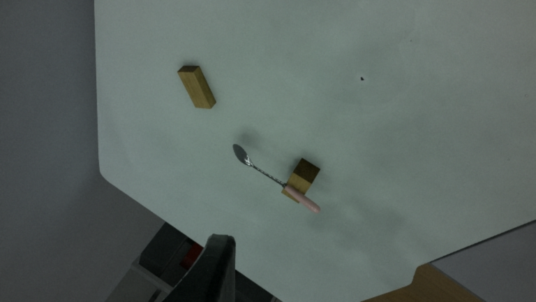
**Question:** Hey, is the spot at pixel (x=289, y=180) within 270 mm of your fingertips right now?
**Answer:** nope

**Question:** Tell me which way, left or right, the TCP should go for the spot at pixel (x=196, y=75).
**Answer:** Left, I think.

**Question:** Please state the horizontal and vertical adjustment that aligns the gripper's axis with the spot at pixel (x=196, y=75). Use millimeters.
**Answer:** To line the gripper up with the spot at pixel (x=196, y=75) in its own frame, it should move 114 mm left and 26 mm down.

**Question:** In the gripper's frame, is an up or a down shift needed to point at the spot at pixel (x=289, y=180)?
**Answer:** For pointing at the spot at pixel (x=289, y=180), the required vertical shift in the gripper's frame is down.

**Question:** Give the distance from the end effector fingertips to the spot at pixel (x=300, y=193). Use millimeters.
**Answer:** About 445 mm.

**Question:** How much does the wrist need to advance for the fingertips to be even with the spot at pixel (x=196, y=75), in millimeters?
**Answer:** Estimated 429 mm.

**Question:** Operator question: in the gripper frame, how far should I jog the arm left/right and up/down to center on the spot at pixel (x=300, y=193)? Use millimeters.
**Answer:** Move the gripper 17 mm right and 178 mm down.

